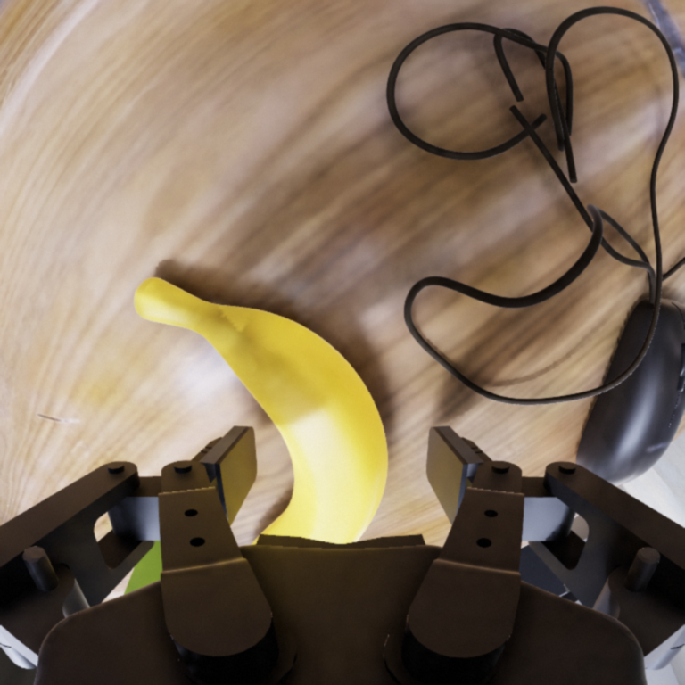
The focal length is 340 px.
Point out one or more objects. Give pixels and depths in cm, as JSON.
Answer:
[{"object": "yellow banana", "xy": [301, 398], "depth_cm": 9.3}]

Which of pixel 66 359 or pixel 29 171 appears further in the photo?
pixel 66 359

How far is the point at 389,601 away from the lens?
0.038m

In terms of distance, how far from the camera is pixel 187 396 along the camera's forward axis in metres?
0.130

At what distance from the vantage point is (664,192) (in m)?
0.089

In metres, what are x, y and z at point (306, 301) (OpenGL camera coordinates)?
(-0.012, 0.014, -0.113)

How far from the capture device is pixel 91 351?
4.74 inches

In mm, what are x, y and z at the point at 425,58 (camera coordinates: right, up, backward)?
(26, 89, -77)

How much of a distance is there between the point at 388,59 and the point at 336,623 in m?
0.133

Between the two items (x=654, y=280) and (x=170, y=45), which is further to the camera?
(x=654, y=280)

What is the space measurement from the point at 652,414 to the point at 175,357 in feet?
0.671

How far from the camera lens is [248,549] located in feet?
0.164

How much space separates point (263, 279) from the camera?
0.358ft

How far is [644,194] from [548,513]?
0.427ft

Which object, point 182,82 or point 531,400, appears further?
point 531,400

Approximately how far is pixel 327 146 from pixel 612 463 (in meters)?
0.180

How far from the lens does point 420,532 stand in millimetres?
173

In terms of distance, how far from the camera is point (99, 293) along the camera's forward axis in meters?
0.109
